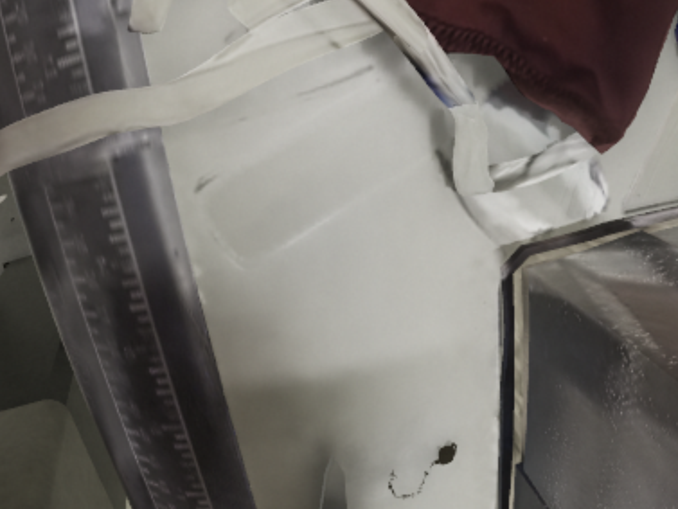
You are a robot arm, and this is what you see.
Who is nearer to the camera, the point at (x=610, y=234) or the point at (x=624, y=283)?
(A) the point at (x=624, y=283)
(B) the point at (x=610, y=234)
Answer: A
Which of the point at (x=603, y=18) and the point at (x=15, y=378) is at the greater distance from the camera?
(A) the point at (x=603, y=18)
(B) the point at (x=15, y=378)
Answer: B
The point at (x=624, y=283) to the point at (x=15, y=378), how far?
(A) 13.1 inches
(B) 53.4 inches
(C) 26.4 inches
Answer: A
How far does the camera sit from the point at (x=574, y=301)?
(A) 5.0 inches
(B) 2.6 inches
Answer: A
How far away does the point at (x=504, y=475) sit from the point where this was shot?
(A) 3.7 inches
(B) 15.4 inches
(C) 7.6 inches
(D) 31.4 inches
Answer: C
